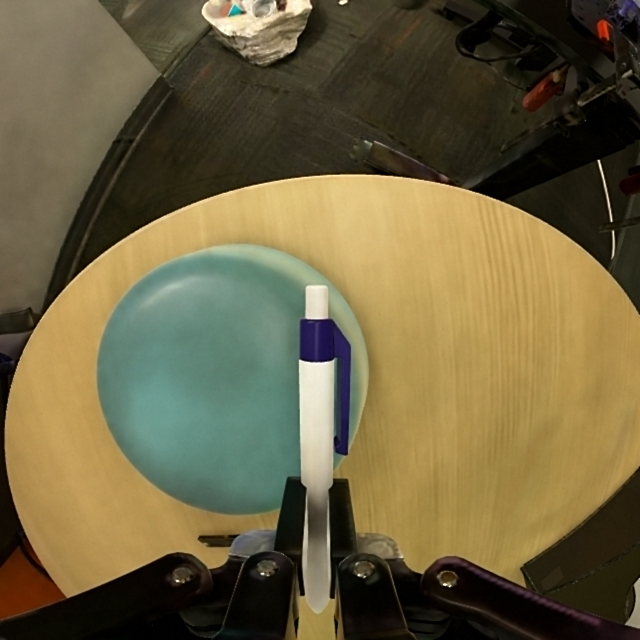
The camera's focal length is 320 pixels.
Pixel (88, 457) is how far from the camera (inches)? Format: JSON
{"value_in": 9}
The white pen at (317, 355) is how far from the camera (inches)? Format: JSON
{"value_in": 3}
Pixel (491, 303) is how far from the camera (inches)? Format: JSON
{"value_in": 8}
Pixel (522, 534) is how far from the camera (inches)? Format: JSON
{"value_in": 9}
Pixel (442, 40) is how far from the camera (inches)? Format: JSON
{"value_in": 32}
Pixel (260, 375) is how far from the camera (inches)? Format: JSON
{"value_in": 5}
